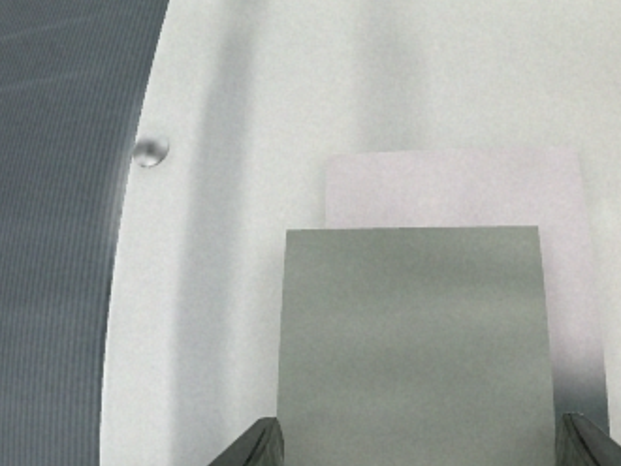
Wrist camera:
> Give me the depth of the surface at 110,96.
14.5 centimeters.
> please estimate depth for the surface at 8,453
11.7 centimeters.
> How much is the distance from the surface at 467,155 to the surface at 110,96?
9.5 centimeters.
